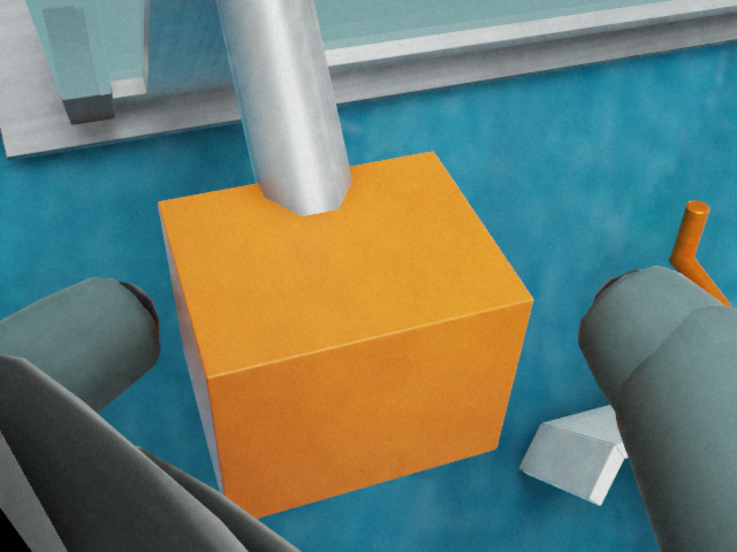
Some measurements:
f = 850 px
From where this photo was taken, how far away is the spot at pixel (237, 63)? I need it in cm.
Roughly 9.1 centimetres.

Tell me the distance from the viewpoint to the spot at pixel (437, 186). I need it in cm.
Roughly 9.4 centimetres.

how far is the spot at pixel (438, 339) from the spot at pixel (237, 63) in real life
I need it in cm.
Roughly 3.7 centimetres.

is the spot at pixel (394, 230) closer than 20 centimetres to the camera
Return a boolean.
True

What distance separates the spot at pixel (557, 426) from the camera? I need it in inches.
Roughly 6.8 inches.

